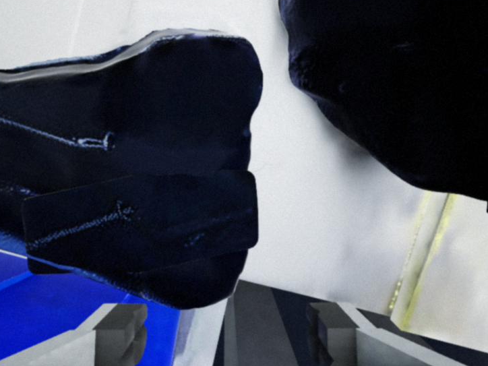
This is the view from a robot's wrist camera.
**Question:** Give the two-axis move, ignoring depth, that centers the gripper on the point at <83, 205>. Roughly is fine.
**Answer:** Relative to where the gripper currently aims, the point at <83, 205> lies 0.19 m to the left and 0.03 m up.

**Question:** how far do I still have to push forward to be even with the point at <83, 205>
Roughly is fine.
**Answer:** Measured along the approach axis, the fingertips are short of the point at <83, 205> by 0.20 m.

